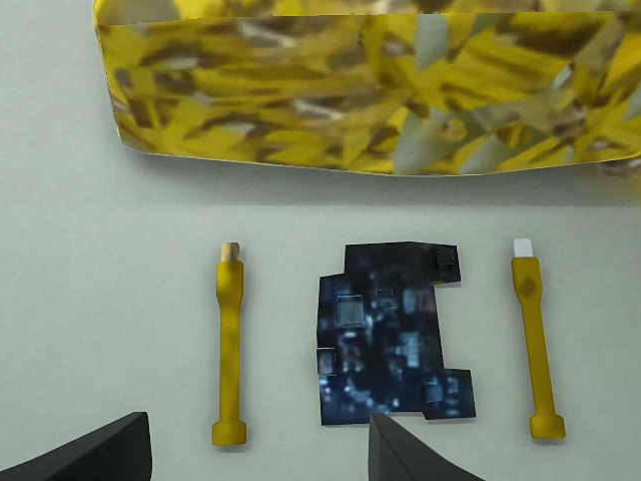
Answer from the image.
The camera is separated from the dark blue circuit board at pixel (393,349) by 192 mm.
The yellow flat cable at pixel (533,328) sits 194 mm from the camera.
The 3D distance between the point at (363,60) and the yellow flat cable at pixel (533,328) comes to 105 mm.
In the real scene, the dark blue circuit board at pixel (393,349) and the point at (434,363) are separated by 14 mm, point to point.
